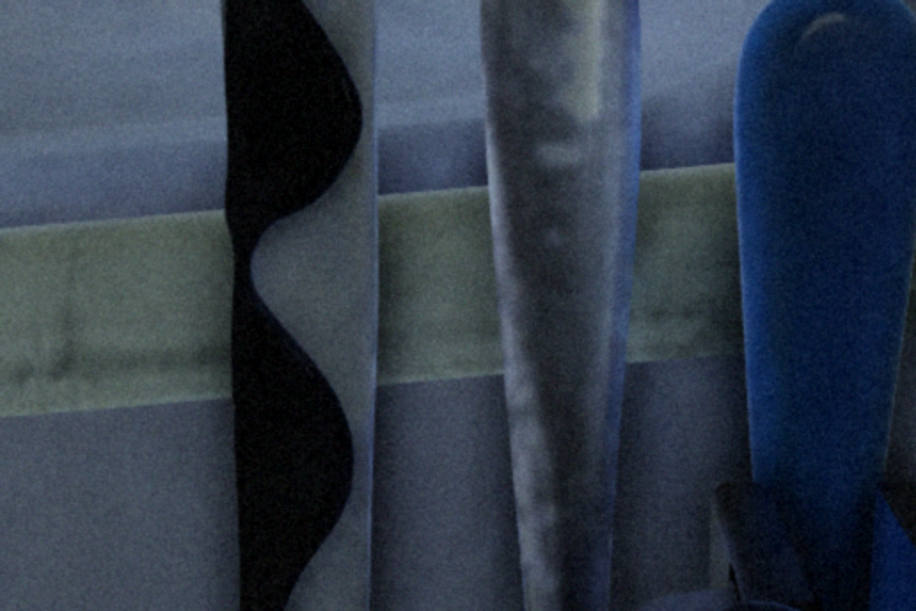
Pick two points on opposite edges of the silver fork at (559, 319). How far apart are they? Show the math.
True size ≈ 1.6 cm
Opposite edges: (499, 319), (627, 319)
Apparent size = 627 − 499 = 128 px
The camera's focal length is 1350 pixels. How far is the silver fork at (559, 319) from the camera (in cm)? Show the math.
Distance = focal length × true size ÷ apparent size = 1350 × 1.6 ÷ 128 = 16.9 cm
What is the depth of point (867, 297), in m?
0.156
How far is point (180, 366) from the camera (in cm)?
17.5
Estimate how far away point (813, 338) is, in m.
0.157
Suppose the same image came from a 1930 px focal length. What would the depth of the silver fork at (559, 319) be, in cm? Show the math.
Distance = focal length × true size ÷ apparent size = 1930 × 1.6 ÷ 128 = 24.1 cm
